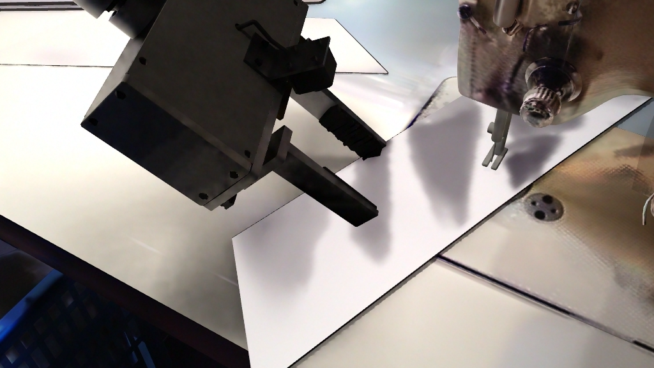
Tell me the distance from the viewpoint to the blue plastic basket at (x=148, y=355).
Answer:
86.5 cm
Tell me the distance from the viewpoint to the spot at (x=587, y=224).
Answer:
43.6 cm
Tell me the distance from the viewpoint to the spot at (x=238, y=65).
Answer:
37.3 cm
